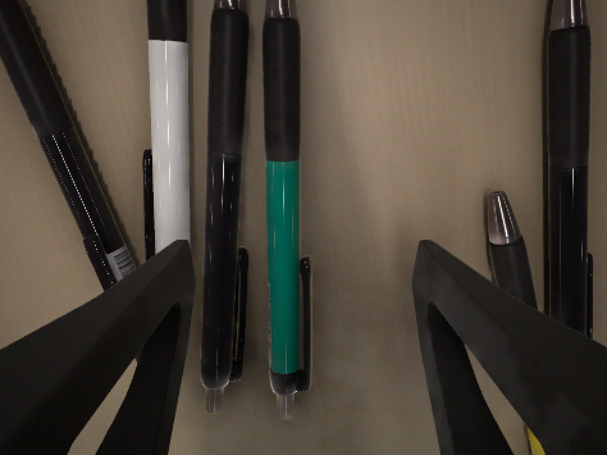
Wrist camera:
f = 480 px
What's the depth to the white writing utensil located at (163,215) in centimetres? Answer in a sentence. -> It's roughly 14 cm from the lens.
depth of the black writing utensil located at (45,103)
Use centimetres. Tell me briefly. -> Approximately 13 cm.
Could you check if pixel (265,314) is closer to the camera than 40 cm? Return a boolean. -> true
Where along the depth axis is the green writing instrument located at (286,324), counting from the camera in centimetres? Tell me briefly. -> Close to 15 cm.
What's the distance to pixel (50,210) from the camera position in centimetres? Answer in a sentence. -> It's about 15 cm away.
